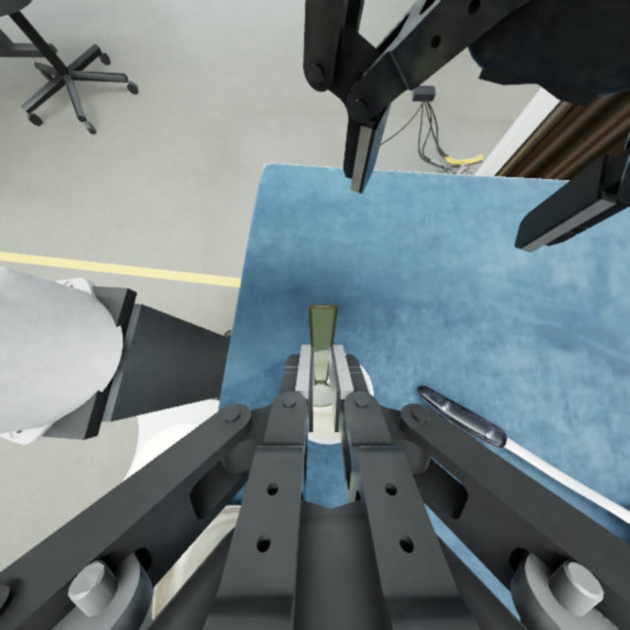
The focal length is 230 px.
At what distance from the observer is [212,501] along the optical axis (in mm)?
69

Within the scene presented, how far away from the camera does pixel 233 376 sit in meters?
0.264

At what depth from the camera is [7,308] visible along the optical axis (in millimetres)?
186

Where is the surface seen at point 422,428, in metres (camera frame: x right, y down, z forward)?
(0.033, 0.035, 0.070)

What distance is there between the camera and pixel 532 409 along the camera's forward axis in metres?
0.246

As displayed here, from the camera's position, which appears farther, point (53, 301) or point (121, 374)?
point (121, 374)

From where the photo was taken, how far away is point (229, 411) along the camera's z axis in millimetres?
74

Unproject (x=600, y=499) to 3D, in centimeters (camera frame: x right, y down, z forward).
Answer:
(25.3, 16.3, 20.1)

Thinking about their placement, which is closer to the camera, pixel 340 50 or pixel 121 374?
pixel 340 50

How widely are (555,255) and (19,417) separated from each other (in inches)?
24.05

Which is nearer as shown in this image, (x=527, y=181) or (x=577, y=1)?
(x=577, y=1)

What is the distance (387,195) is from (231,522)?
0.429 metres

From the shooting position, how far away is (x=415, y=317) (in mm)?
275

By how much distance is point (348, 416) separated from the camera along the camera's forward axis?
74mm

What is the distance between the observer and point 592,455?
0.767 feet

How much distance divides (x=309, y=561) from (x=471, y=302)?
0.309 metres

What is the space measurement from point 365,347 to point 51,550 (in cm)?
25.0
